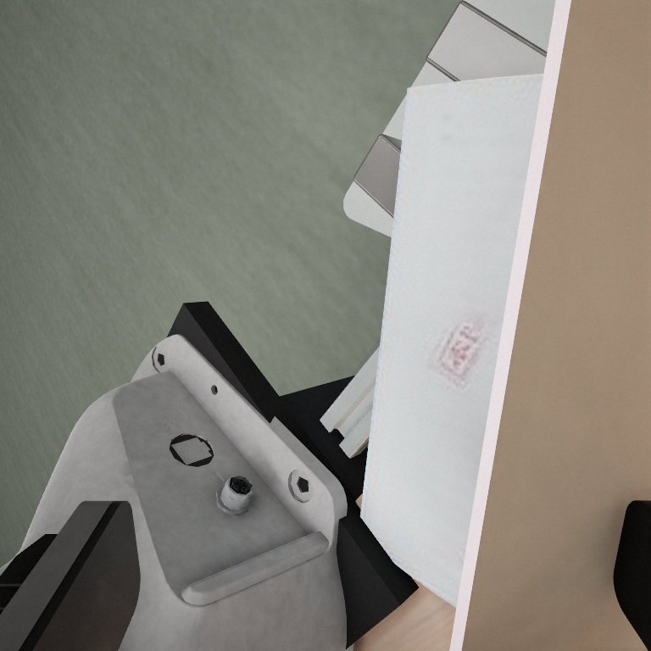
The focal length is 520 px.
- tool tip to pixel (30, 540), distance please
Report lengths in millimeters.
- Right now, pixel (30, 540) is 208 mm from the gripper tips.
- Along the gripper frame's vertical axis, how far is pixel (361, 180) from where the gripper points (millimeters)?
- According to the wrist camera, pixel (361, 180) sits relative to the claw's center line at 54 mm up.
- Quick one: fingertip distance to pixel (420, 232) (millimeters)?
- The distance from the fingertips to pixel (420, 232) is 153 mm.
- How far is pixel (361, 180) from where the picture was taken (millimeters)?
- Along the camera's viewing axis, pixel (361, 180) is 291 mm out.
